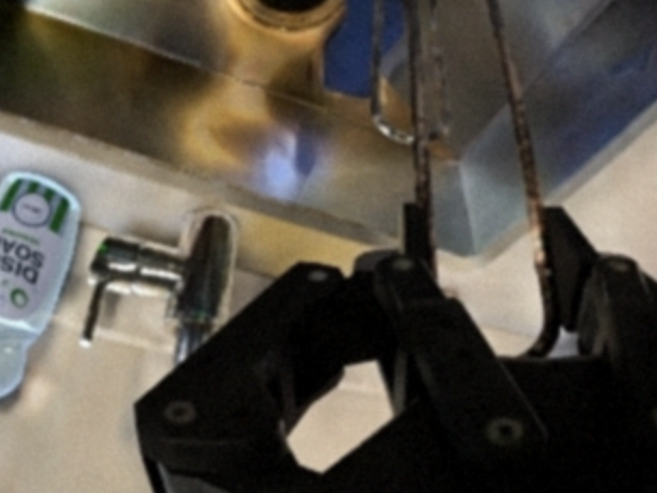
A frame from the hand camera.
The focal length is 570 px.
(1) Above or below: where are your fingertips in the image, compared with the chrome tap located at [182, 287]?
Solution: above
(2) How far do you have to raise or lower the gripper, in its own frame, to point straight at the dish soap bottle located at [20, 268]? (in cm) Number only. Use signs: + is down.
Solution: +12.1
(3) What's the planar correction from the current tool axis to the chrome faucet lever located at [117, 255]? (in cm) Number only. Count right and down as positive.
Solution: (-24.4, +12.5)
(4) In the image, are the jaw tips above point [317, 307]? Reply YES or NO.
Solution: YES
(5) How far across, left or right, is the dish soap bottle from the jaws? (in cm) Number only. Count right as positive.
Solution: -31.9
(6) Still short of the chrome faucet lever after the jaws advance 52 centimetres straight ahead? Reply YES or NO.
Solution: NO
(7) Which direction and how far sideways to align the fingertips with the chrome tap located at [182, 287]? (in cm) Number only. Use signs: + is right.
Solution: -19.2
